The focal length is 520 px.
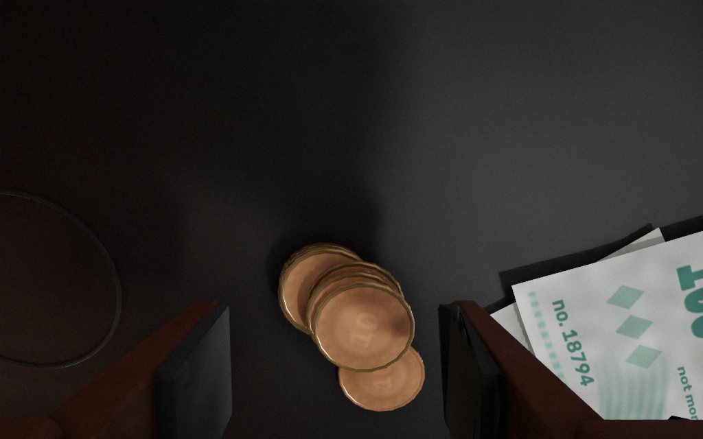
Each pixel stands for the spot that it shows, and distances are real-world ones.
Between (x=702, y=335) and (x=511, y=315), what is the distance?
0.056 metres

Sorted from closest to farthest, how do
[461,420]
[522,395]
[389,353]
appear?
[522,395], [461,420], [389,353]

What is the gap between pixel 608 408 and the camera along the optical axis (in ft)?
0.519

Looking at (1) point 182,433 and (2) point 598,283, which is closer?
(1) point 182,433

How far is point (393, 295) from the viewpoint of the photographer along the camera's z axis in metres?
0.132

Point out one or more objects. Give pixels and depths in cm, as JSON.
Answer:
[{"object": "stacked coin", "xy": [352, 316], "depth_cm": 13.3}]

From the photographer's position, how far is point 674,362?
0.153 m

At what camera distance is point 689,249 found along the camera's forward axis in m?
0.142

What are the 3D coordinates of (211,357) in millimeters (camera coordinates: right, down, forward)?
(-27, 26, 98)

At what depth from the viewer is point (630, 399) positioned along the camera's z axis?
0.516ft

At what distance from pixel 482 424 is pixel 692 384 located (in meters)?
0.115

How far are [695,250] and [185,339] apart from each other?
13.4 cm

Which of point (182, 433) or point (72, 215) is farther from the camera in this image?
point (72, 215)

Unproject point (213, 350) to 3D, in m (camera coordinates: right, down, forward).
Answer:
(-0.027, 0.025, 0.100)

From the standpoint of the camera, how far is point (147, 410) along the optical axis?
0.075 metres

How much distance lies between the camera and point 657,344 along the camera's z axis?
0.151m

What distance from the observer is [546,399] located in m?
0.068

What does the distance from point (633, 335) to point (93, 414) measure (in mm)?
143
